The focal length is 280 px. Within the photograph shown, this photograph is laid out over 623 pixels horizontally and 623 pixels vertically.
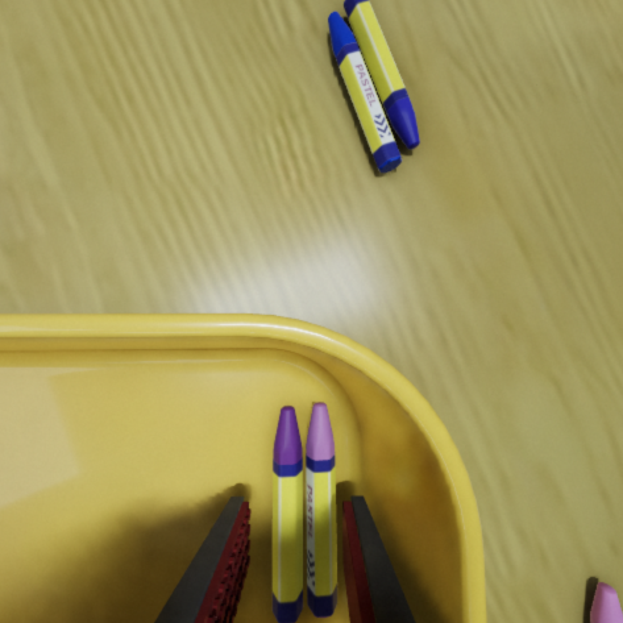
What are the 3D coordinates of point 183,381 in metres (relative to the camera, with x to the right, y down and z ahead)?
(-0.052, 0.029, 0.114)

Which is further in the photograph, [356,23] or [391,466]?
[356,23]

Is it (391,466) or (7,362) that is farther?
(7,362)

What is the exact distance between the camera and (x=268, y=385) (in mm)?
116

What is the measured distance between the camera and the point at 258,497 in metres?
0.11

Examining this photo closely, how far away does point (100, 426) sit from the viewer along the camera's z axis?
0.11 metres

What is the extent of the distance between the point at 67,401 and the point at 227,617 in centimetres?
9.4

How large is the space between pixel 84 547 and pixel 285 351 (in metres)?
0.11

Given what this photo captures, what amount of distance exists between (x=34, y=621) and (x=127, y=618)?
0.03 meters

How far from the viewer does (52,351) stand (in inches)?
4.17

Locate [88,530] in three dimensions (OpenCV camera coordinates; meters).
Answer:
(-0.085, 0.084, 0.109)

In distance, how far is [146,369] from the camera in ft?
0.37

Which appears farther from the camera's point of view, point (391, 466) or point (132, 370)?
point (132, 370)

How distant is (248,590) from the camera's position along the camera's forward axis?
11.1 cm

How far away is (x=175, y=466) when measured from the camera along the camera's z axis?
112mm

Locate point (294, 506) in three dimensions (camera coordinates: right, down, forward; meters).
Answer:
(-0.006, 0.073, 0.104)

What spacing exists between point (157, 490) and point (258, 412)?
48mm

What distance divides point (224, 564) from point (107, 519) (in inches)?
2.66

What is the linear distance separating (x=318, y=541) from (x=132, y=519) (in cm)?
7.2

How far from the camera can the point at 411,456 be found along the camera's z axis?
0.07 metres

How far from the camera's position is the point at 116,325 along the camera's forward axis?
0.05m
